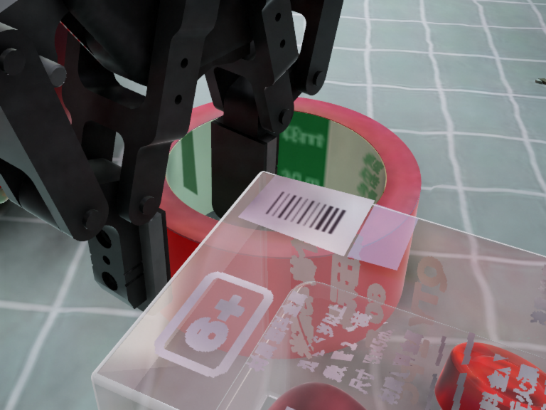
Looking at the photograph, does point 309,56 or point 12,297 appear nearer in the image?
point 309,56

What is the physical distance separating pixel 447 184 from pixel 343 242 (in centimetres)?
17.9

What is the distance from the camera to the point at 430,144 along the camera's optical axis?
1.189ft

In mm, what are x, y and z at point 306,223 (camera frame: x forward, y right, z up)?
(173, 8, -4)

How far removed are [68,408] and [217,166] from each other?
0.297ft

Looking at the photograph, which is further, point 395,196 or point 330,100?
point 330,100

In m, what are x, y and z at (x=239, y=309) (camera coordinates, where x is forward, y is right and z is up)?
(0.150, -0.007, -0.021)

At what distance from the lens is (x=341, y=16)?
49.0 cm

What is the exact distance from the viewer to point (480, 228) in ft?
1.016

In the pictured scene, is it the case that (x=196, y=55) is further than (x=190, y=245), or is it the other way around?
(x=190, y=245)

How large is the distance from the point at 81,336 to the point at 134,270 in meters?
0.059

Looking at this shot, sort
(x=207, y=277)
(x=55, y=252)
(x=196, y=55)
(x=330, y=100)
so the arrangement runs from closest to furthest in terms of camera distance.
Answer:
(x=207, y=277) → (x=196, y=55) → (x=55, y=252) → (x=330, y=100)

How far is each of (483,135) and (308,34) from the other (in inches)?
6.64

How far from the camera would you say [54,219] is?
0.175 m

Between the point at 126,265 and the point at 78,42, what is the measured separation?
0.200 feet

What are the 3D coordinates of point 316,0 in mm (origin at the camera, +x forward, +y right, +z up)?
(226, 13, 63)

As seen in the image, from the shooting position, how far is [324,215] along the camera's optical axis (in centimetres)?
17.5

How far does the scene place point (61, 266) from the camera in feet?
0.922

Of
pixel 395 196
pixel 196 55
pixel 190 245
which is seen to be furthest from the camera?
pixel 395 196

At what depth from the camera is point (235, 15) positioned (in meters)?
0.193

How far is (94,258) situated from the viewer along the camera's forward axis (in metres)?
0.211

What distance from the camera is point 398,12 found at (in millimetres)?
500

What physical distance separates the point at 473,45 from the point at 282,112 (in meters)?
0.269
